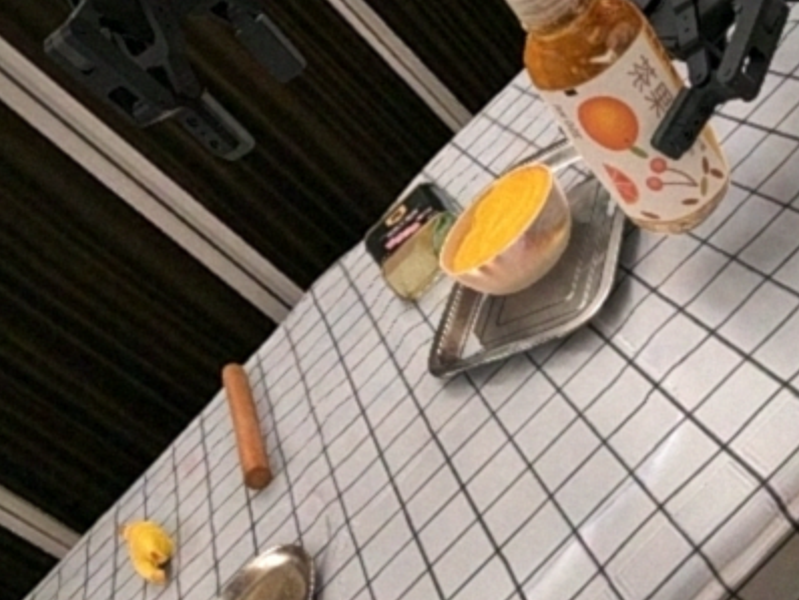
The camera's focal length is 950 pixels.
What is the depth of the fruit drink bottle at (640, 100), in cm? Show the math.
Real size ≈ 7.3 cm
Edge pixels: (572, 144), (679, 76)
Size in pixels = √((679 - 572)² + (144 - 76)²) = 127 px
Depth = focal length · real size / size in pixels = 950 · 7.3 / 127 = 54.6 cm
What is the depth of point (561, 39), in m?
0.511
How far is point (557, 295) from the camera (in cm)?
72.6
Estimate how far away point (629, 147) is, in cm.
54.7
